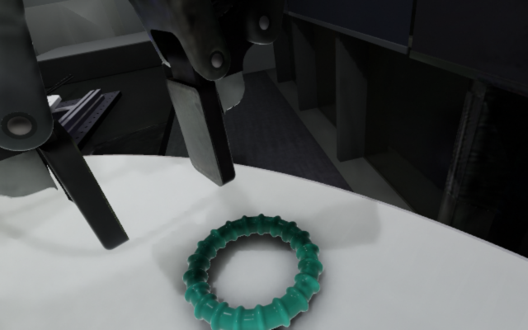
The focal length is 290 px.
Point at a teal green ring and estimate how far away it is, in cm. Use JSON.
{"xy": [295, 294], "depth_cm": 11.6}
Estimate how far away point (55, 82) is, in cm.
102.2
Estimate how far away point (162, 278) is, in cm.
14.5
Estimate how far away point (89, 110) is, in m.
0.658
